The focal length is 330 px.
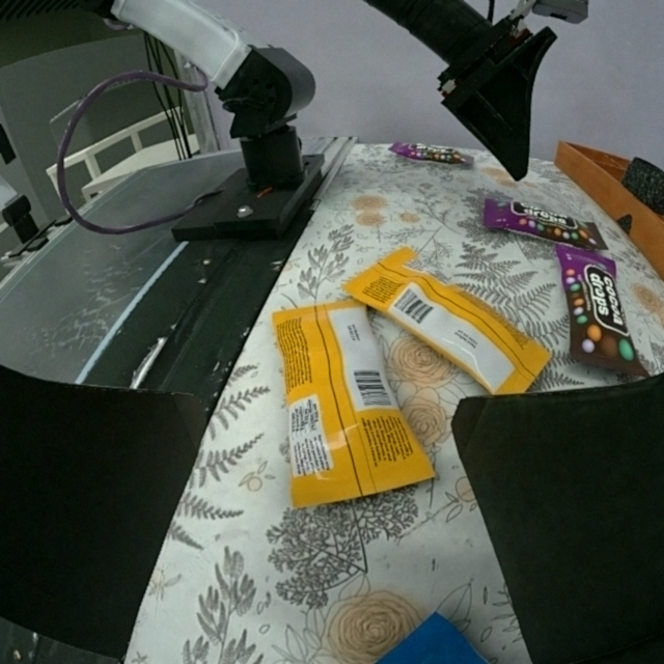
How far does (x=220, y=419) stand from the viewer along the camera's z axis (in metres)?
0.173

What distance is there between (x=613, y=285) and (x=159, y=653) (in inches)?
14.67

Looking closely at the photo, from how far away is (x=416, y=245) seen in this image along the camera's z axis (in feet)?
0.886

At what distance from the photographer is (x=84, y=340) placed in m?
0.228

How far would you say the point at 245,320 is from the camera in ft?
0.737

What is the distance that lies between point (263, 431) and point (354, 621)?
10.7cm

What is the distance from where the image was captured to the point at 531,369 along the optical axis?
15.9 centimetres

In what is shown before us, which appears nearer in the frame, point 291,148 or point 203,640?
point 203,640

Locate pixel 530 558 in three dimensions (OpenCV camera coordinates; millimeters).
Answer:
(40, 46, 46)

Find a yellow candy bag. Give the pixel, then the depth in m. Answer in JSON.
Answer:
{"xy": [366, 453], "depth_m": 0.136}

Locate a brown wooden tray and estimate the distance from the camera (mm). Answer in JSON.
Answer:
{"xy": [604, 176], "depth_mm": 291}

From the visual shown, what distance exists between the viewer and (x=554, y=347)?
0.181 meters

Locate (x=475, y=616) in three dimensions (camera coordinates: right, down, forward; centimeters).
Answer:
(6.1, 12.0, 9.1)

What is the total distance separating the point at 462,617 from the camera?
0.092m

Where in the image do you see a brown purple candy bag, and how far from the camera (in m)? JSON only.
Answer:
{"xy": [590, 278], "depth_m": 0.193}

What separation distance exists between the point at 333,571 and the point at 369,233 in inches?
10.36

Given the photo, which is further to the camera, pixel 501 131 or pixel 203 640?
pixel 501 131

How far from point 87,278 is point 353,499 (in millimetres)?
366

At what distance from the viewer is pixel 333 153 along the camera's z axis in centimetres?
48.4

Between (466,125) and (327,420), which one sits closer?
(327,420)
